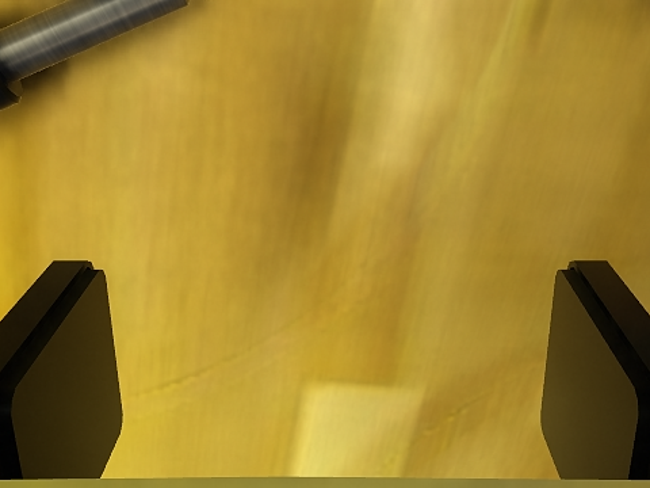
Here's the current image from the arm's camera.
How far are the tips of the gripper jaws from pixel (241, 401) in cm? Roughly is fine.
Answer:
10 centimeters.
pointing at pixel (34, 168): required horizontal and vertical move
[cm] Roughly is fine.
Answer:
Left by 7 centimeters, then up by 1 centimeter.
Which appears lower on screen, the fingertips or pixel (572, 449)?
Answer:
Pixel (572, 449) is lower in the camera image.
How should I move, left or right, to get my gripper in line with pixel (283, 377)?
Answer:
Left.
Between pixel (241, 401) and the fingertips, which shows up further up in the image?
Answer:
The fingertips are further up in the image.
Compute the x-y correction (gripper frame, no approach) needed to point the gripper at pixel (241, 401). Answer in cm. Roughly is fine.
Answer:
Shift 3 centimeters left and 6 centimeters down.
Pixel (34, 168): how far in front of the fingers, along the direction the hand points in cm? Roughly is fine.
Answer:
5 centimeters.
